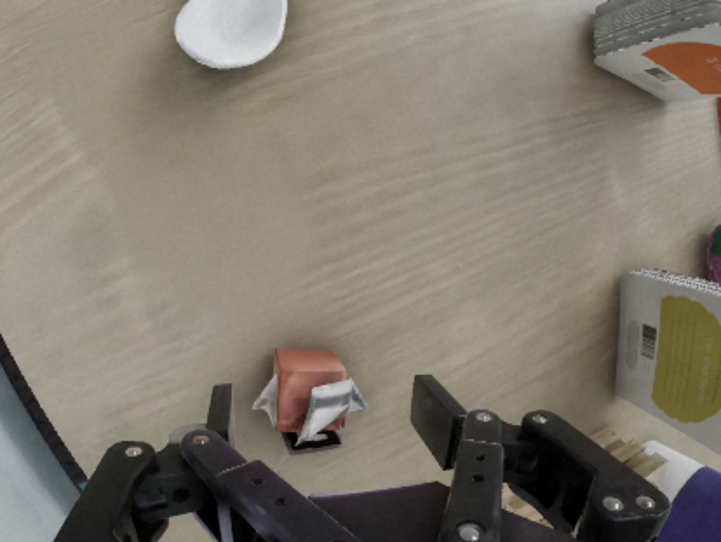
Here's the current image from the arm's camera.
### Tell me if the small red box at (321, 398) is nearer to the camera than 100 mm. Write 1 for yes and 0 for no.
0

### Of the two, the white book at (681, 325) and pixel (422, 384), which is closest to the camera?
Pixel (422, 384)

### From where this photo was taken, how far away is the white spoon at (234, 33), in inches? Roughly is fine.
Roughly 6 in

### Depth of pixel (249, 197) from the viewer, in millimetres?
Roughly 179 mm

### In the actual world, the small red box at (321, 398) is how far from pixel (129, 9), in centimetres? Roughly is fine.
Roughly 19 cm

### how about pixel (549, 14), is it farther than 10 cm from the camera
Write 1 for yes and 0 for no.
1

